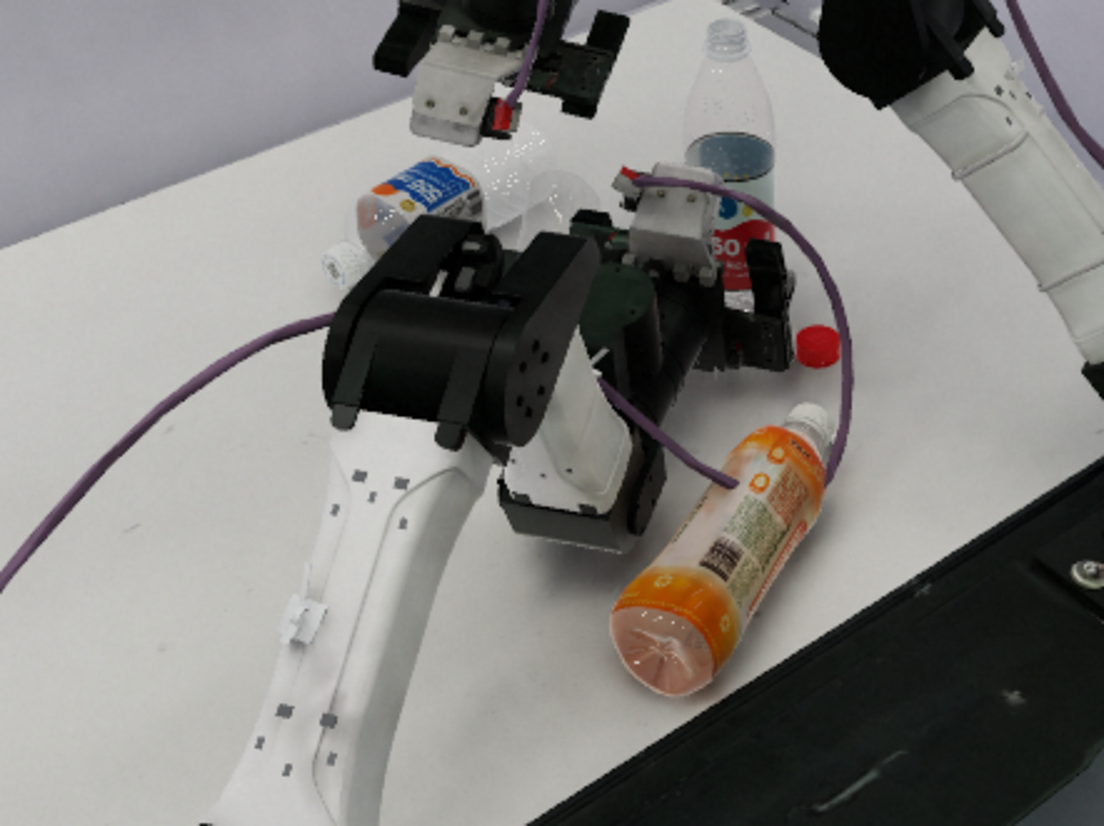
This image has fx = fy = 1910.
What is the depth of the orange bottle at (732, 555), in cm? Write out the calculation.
Actual size ≈ 6.3 cm
Edges: (684, 519), (771, 585)
Size in the image = sqrt((771 - 684)^2 + (585 - 519)^2) = 109 px
Distance from the camera = focal length * actual size / size in the image = 1910 * 6.3 / 109 = 110.4 cm
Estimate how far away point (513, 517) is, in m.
1.101
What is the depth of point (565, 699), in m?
1.059
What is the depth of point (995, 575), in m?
1.129
